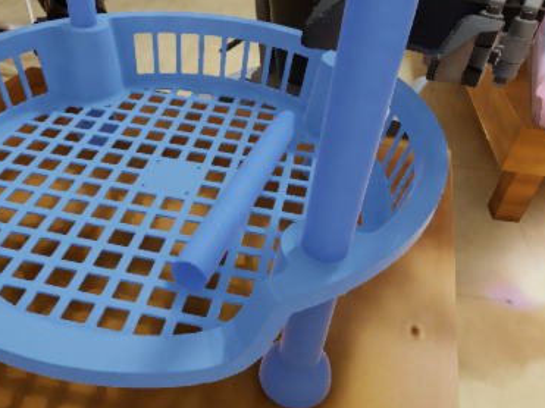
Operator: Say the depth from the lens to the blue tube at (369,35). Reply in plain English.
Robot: Measured from the camera, the blue tube at (369,35) is 0.154 m away.
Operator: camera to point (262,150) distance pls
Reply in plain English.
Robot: Along the camera's viewing axis, point (262,150) is 0.344 m out.
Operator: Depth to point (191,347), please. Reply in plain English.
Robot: Looking through the camera, point (191,347) is about 0.216 m away.
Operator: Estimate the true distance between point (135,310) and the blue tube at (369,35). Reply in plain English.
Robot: The blue tube at (369,35) lies at a distance from point (135,310) of about 0.175 m.
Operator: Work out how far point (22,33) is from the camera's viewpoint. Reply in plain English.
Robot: Relative to the camera, point (22,33) sits at a depth of 0.376 m.
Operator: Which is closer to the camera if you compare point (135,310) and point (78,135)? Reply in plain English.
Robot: Comparing point (135,310) and point (78,135), the smaller distance from the camera belongs to point (135,310).
